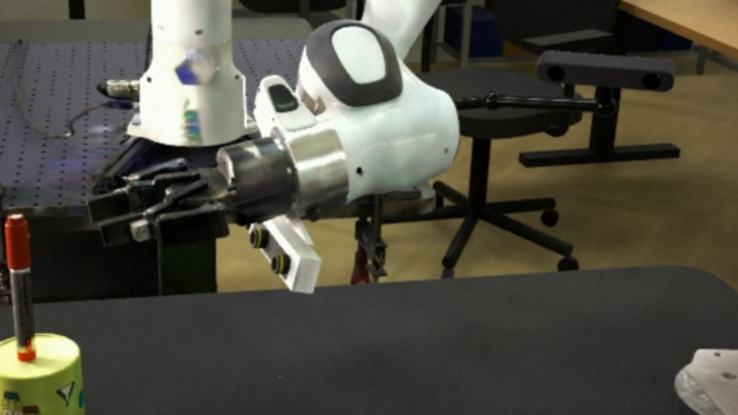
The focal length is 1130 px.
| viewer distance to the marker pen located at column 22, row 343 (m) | 1.0 |
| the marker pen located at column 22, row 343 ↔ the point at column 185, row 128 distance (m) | 0.6 |
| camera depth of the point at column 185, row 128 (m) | 1.6 |
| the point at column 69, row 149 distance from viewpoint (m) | 1.7 |
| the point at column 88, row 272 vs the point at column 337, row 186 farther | point at column 88, row 272 |
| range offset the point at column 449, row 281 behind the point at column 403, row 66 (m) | 0.3 |
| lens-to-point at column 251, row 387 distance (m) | 1.2 |
